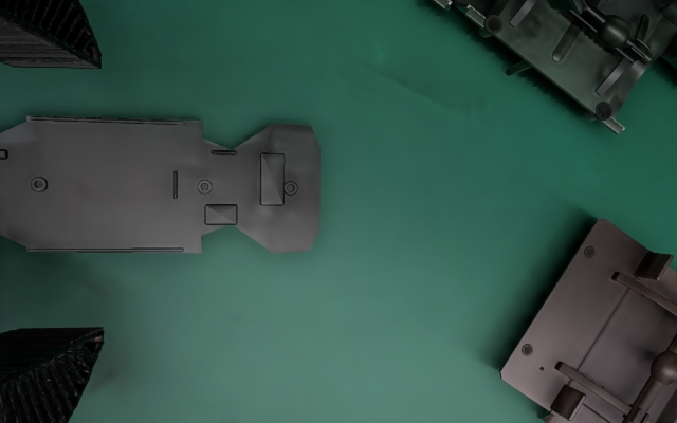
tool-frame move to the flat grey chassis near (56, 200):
left: 0.02 m / down: 0.00 m / forward: 0.03 m
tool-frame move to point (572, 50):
right: 0.16 m / up: 0.05 m / forward: 0.05 m
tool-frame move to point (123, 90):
right: 0.00 m / up: 0.04 m / forward: 0.04 m
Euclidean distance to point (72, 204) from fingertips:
0.03 m
